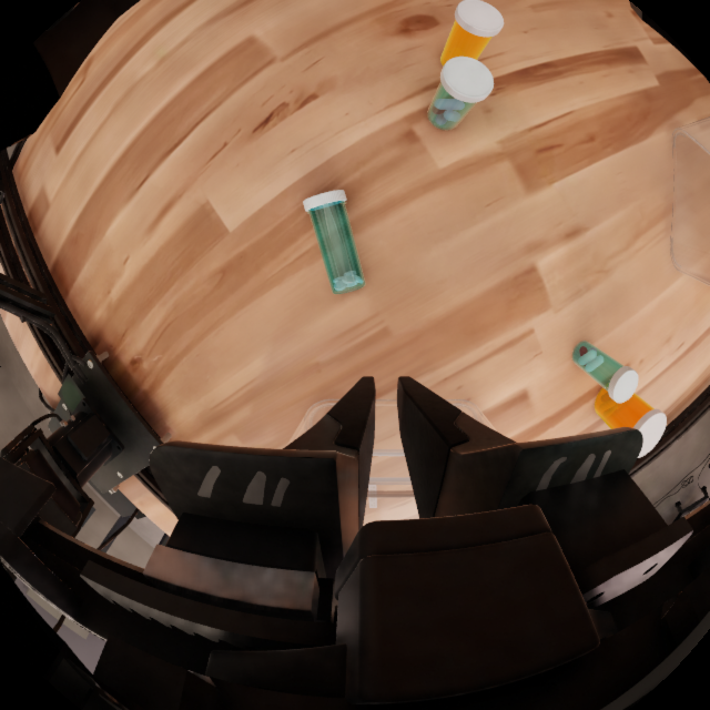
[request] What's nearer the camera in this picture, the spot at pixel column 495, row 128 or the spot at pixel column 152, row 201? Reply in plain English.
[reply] The spot at pixel column 495, row 128, I think.
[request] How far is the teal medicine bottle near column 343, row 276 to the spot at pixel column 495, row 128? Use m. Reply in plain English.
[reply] It comes to 0.150 meters.
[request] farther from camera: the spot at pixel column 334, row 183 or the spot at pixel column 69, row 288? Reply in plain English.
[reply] The spot at pixel column 69, row 288 is the farther one.
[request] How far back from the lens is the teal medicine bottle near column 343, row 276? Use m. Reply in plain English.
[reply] About 0.181 meters.
